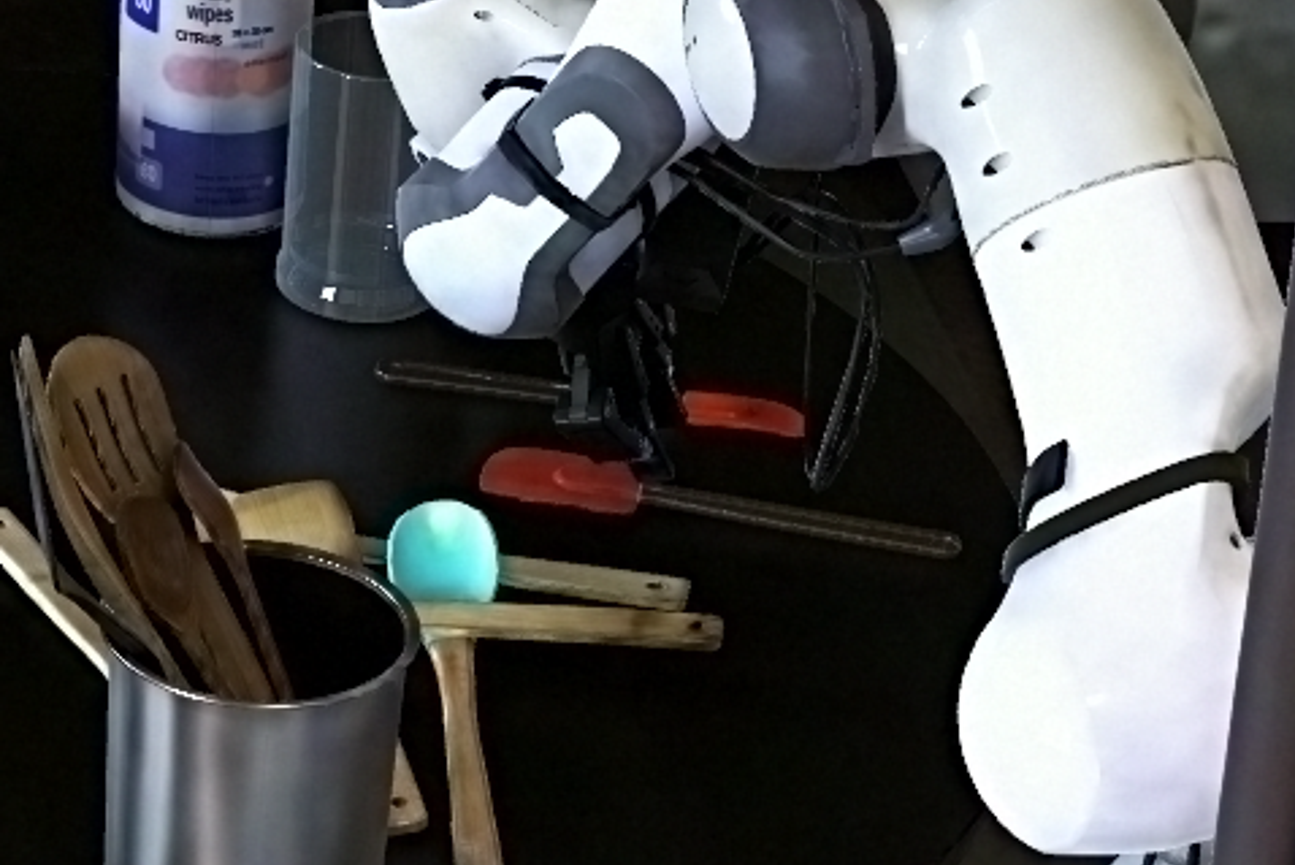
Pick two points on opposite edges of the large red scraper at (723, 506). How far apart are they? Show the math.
True size ≈ 26.0 cm
Edges: (483, 466), (961, 546)
Size in the image = √((961 − 483)² + (546 − 466)²) = 485 px
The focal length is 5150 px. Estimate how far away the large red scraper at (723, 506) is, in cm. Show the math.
Distance from the camera = focal length × true size ÷ size in the image = 5150 × 26.0 ÷ 485 = 276.1 cm
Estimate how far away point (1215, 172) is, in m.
2.000
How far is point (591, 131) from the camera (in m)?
2.298
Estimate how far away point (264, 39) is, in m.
2.905
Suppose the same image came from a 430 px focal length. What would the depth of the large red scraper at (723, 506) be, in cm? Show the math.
Distance from the camera = focal length × true size ÷ size in the image = 430 × 26.0 ÷ 485 = 23.1 cm
